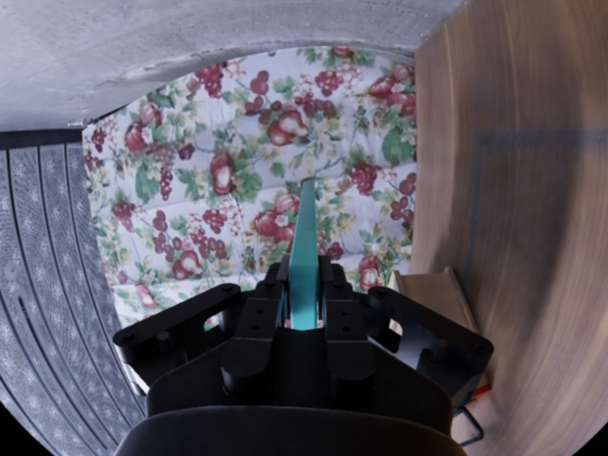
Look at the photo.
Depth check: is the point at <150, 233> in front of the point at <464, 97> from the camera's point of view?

no

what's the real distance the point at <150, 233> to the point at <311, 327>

26.3 inches

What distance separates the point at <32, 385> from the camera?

27.6 inches

